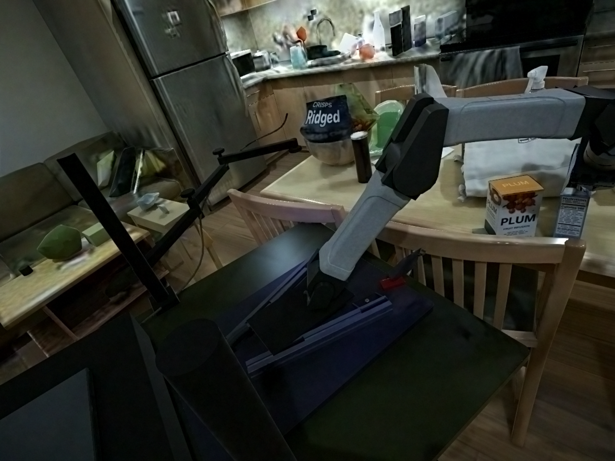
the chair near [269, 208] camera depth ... 39 inches.
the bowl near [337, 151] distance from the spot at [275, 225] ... 15 inches.
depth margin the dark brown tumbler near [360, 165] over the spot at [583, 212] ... 19 inches.
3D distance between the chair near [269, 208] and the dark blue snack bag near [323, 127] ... 16 inches.
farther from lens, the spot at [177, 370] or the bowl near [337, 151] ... The bowl near [337, 151].
